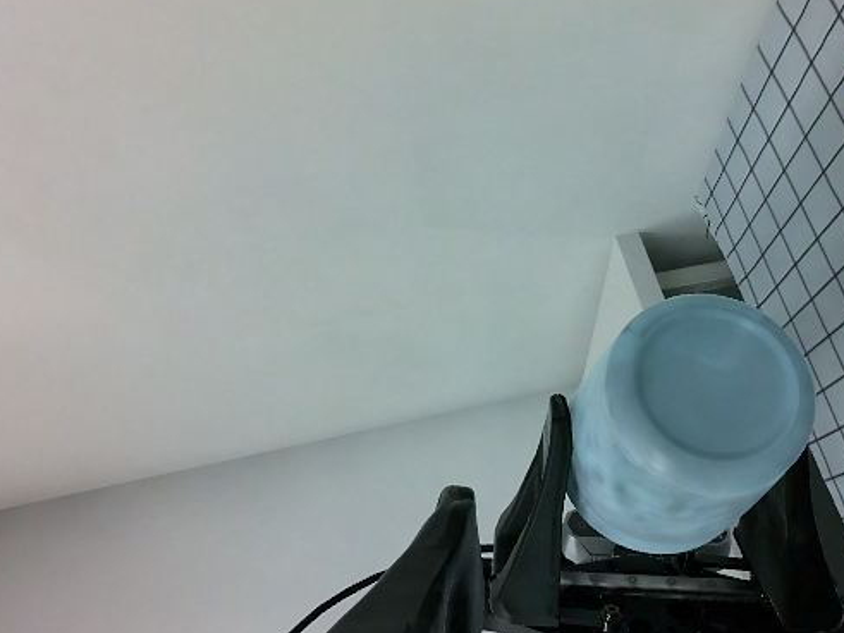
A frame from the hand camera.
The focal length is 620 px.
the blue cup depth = 6.5 inches
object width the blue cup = 2.3 inches
